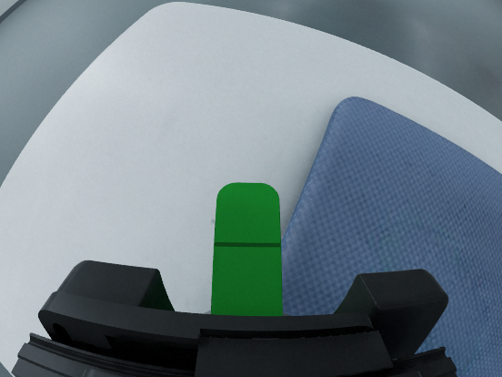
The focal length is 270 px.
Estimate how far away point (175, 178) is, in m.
0.255
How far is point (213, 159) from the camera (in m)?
0.263
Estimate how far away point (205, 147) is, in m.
0.269
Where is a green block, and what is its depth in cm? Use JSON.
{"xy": [256, 285], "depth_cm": 10.9}
